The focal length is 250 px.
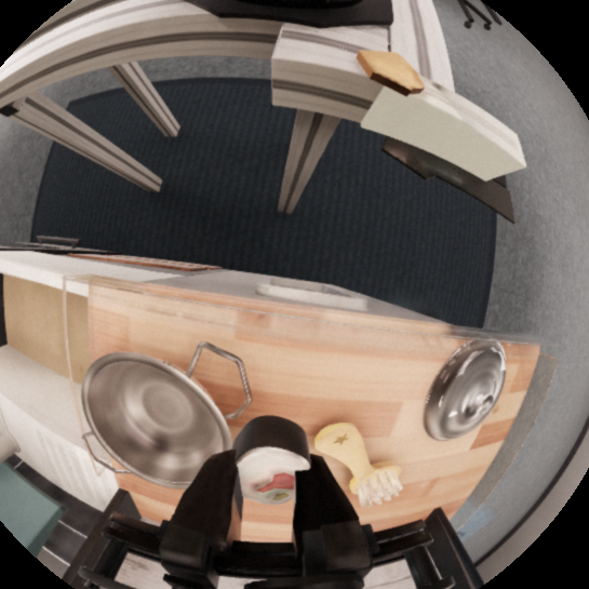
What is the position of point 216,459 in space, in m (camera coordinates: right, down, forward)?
(-0.027, 0.059, 0.071)

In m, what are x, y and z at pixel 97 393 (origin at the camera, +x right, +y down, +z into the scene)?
(-0.117, 0.060, 0.105)

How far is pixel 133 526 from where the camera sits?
0.038 m

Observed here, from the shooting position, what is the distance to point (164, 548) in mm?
30

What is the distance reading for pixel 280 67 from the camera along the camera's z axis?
7.7cm

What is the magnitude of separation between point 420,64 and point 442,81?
0.015 meters

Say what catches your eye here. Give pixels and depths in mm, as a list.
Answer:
- yellow brush [364, 476]: 133 mm
- silver pot lid [472, 378]: 134 mm
- sushi [263, 478]: 71 mm

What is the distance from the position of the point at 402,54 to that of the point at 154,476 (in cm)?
28.1

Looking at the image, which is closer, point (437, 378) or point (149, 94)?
point (437, 378)

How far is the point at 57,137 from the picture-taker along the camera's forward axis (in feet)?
0.658

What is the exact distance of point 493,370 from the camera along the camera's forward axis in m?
0.136

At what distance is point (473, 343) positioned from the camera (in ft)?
0.460

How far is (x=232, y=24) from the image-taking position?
0.236 ft

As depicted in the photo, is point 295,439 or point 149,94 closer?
point 295,439

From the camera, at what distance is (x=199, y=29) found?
0.073m

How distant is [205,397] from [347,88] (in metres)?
0.160

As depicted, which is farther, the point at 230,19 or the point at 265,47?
the point at 265,47

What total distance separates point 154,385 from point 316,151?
0.287 m
